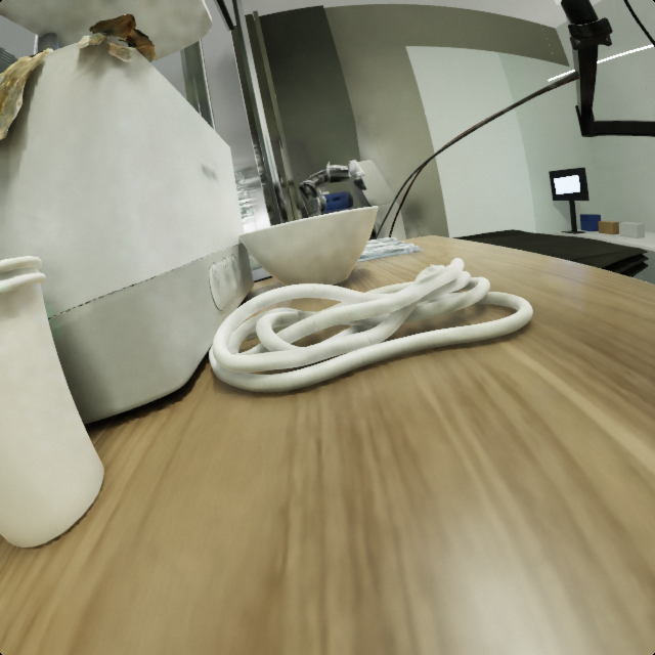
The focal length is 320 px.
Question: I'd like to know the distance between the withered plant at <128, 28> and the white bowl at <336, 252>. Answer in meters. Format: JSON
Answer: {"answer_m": 0.192}

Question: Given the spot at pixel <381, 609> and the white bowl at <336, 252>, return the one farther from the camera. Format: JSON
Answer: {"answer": "white bowl at <336, 252>"}

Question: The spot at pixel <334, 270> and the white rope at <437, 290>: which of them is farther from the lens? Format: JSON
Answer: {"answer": "spot at pixel <334, 270>"}

